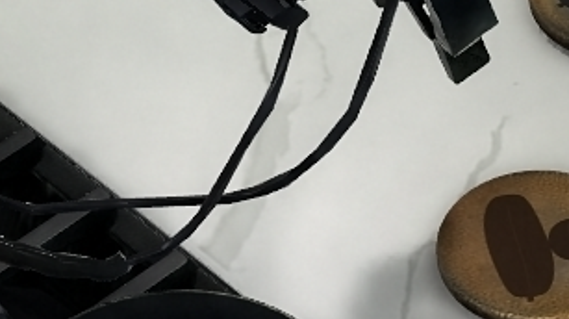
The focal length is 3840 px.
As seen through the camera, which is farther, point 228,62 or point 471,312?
point 228,62

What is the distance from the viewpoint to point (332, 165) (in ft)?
6.454

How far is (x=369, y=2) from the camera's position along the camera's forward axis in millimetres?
2047

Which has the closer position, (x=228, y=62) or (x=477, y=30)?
(x=477, y=30)

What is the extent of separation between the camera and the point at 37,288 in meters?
1.973

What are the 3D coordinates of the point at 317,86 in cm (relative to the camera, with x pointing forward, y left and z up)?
(200.7, -1.7, 3.8)

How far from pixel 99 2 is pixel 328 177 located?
0.182 meters

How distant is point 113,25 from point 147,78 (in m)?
0.045

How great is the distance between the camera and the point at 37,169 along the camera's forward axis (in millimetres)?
1957

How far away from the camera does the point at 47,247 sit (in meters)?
1.910

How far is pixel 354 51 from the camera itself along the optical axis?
6.636 ft

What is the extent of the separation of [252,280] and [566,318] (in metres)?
0.159

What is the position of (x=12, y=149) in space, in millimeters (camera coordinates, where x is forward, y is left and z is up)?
(1952, 138, 5)

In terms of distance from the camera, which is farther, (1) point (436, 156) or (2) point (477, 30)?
(1) point (436, 156)

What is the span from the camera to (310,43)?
202.9 centimetres

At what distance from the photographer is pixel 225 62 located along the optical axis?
202.3 centimetres

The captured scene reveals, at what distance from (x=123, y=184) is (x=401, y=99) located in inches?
6.00
